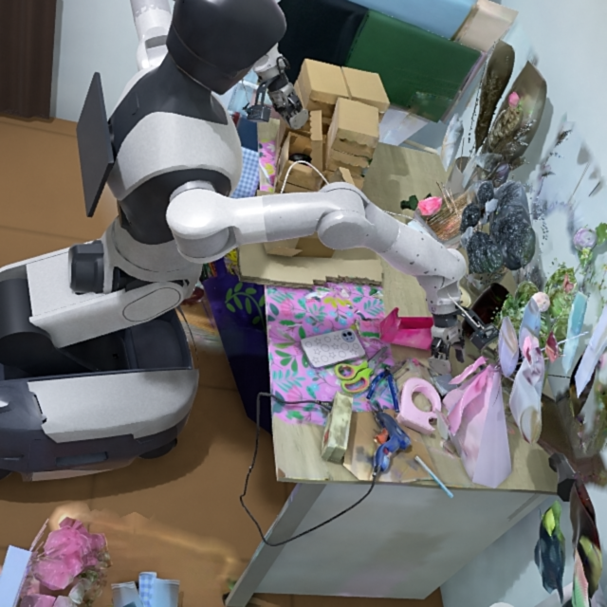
How much farther than the pink wrapped bouquet at (489, 446) is the cardboard box at (317, 151) from the camera (m)? Leave out the unit.
0.29
What's the spatial distance between the cardboard box at (317, 151) and the pink wrapped bouquet at (489, 446) (m)? Leave out the unit.
0.86
How far does the spot at (171, 394) lie from the point of view of this shot (m)? Leave out the unit.
2.06
Compare the depth of the spot at (400, 261) and the spot at (81, 371); which is closer to the camera?
spot at (400, 261)
How far into the scene is the blue handled pliers at (388, 373), counting from the camera (m)? Leave out the unit.
1.76
Range to the light pink tape cutter at (417, 419) (m)? Leave out the unit.
1.68
distance the blue handled pliers at (388, 373) and the light pink tape cutter at (417, 419)
Give it in m. Leave out the unit.
0.14
